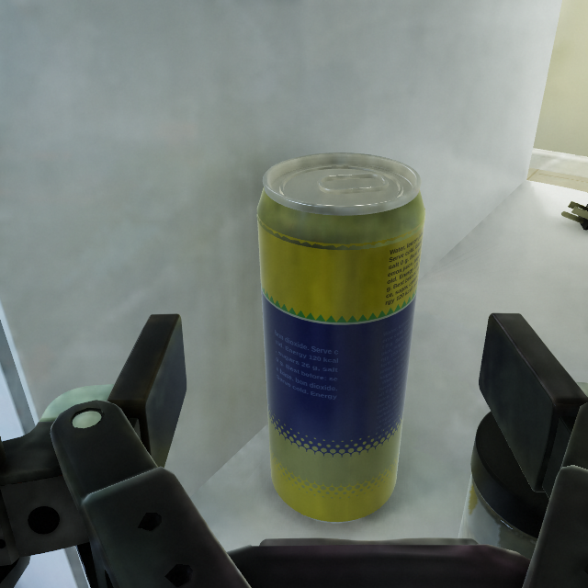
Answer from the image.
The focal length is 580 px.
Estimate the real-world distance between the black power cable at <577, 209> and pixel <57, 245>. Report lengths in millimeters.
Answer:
about 451 mm
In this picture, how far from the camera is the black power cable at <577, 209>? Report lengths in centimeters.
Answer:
about 49.0 cm
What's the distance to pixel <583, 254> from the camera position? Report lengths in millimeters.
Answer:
about 455 mm
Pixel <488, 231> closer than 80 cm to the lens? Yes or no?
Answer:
yes
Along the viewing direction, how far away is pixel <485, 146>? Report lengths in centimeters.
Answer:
about 46.1 cm
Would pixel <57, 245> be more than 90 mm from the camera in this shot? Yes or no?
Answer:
yes
